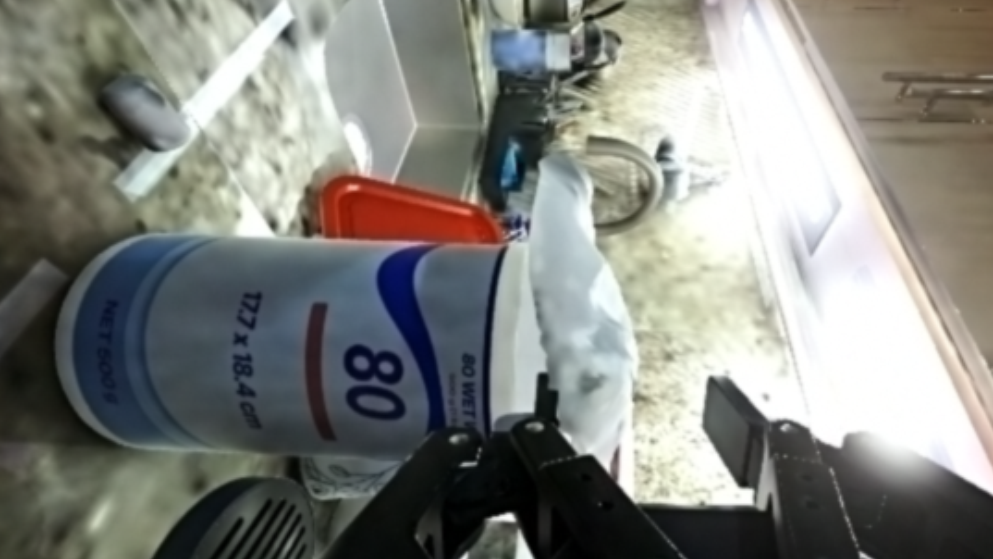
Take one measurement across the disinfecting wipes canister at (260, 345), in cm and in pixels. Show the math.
Physical size ≈ 18.3 cm
Edges: (55, 340), (515, 353)
Size in pixels = sqrt((515 - 55)^2 + (353 - 340)^2) = 460 px
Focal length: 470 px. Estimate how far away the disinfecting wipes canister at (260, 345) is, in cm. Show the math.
Depth = focal length * physical size / size in pixels = 470 * 18.3 / 460 = 18.7 cm
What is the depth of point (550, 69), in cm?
102.1
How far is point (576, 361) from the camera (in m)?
0.152
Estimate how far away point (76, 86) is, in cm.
19.4
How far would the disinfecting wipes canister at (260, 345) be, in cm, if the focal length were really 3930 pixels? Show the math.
Depth = focal length * physical size / size in pixels = 3930 * 18.3 / 460 = 156.3 cm
